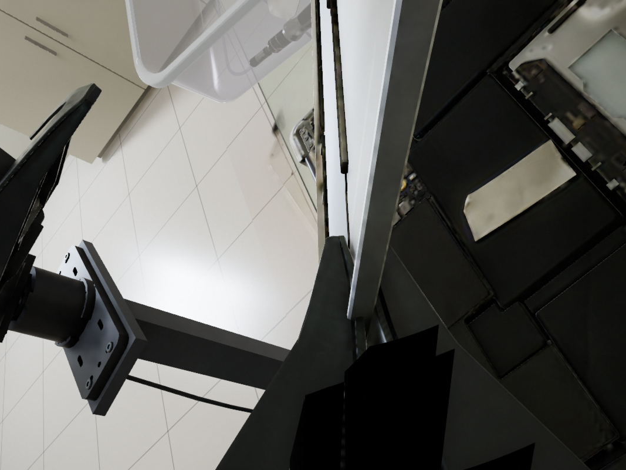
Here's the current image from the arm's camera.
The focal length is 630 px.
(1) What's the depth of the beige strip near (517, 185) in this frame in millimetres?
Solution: ~298 millimetres
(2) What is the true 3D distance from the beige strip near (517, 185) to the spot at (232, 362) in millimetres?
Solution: ~486 millimetres
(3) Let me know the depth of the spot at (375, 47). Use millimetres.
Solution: ~81 millimetres
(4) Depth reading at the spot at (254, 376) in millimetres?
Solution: ~739 millimetres
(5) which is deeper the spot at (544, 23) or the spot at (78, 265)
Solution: The spot at (78, 265)
